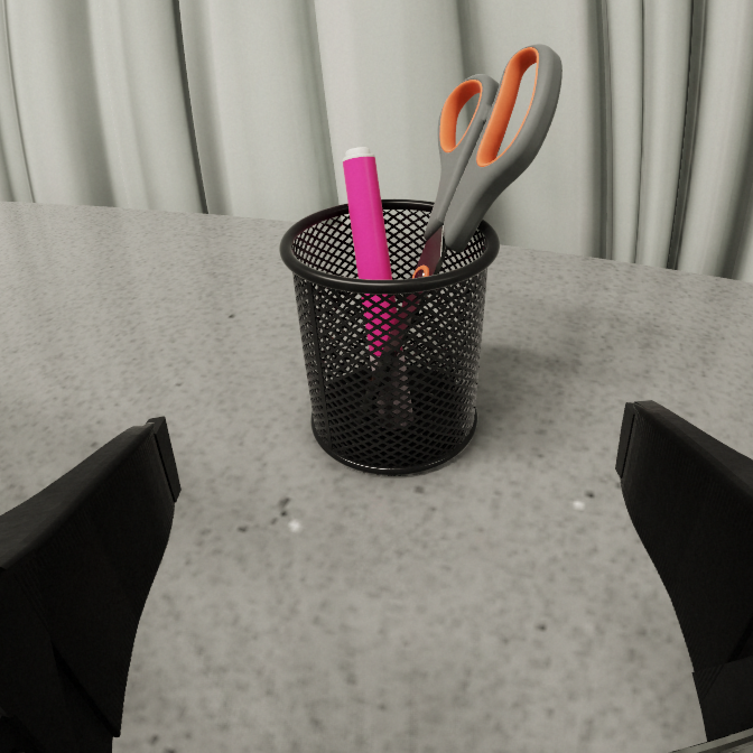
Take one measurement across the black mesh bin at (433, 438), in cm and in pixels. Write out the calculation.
Actual size ≈ 13.1 cm
Edges: (389, 199), (389, 474)
Size in pixels = 474 − 199 = 275 px
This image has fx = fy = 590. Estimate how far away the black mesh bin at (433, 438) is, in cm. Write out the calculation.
Depth = focal length × actual size / size in pixels = 590 × 13.1 / 275 = 28.1 cm
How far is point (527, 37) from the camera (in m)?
0.433
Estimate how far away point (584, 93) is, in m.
0.447
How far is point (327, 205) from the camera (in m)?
0.559
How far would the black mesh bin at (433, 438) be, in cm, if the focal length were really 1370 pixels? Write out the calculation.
Depth = focal length × actual size / size in pixels = 1370 × 13.1 / 275 = 65.3 cm
